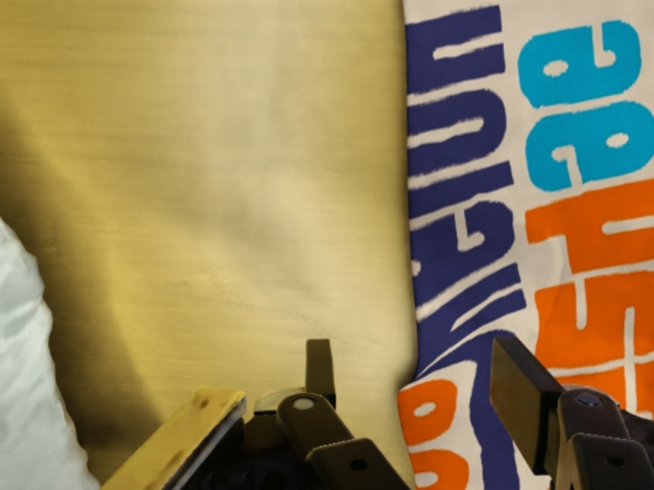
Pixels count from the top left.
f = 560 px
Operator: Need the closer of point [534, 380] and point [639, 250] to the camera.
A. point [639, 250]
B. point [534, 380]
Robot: B.
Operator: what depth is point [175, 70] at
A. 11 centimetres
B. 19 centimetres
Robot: B.
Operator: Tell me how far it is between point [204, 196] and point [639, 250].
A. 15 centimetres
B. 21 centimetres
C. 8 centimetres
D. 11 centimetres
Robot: A.
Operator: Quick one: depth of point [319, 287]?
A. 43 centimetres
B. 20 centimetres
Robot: B.
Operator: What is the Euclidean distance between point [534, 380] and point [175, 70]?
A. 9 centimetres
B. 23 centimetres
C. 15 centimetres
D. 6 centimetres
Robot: C.
